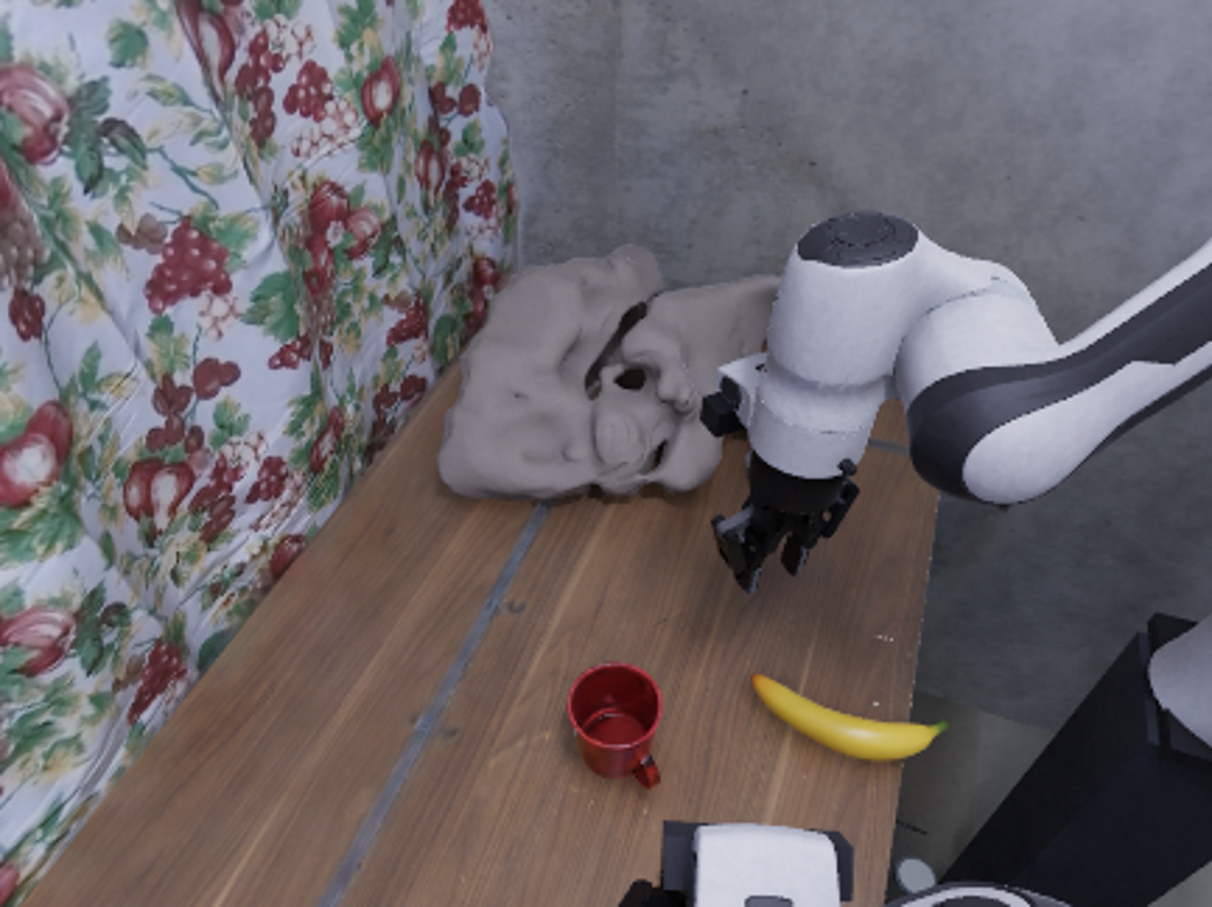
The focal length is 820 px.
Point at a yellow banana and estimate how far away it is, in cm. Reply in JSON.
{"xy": [846, 734], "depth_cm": 80.7}
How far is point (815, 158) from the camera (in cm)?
113.7
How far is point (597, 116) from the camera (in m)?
1.22
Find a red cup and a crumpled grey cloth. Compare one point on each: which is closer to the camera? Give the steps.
Red cup: at (614, 704), depth ~ 85.9 cm
Crumpled grey cloth: at (530, 429), depth ~ 106.0 cm
Compare the depths: 85.9 < 106.0
Closer: red cup
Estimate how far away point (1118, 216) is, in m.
1.04
